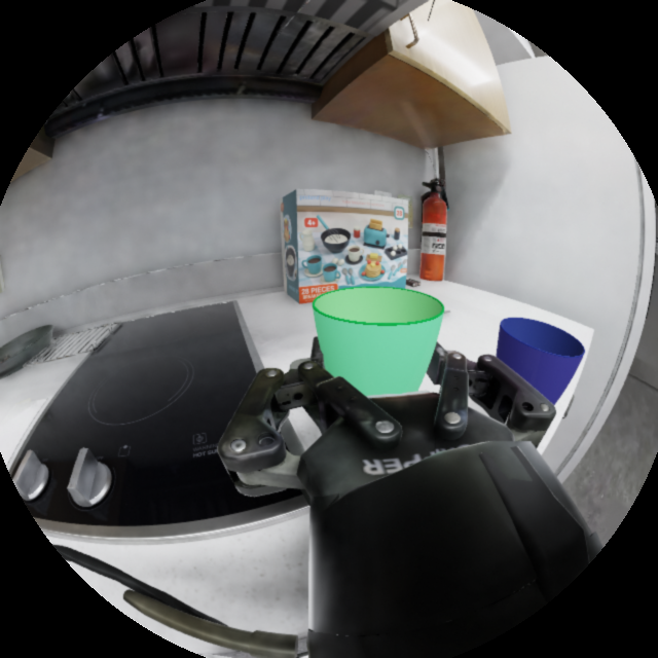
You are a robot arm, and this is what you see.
From the fire extinguisher located at <437, 236> to the stove knob located at <99, 472> it is 88 cm.
With the stove knob located at <99, 472> set to zero depth, point <256, 65> sits at 19 cm.
Between point <304, 260> and point <355, 390>, the one that comes first in depth is point <355, 390>.
From the lens, the fire extinguisher located at <437, 236> is about 69 cm away.
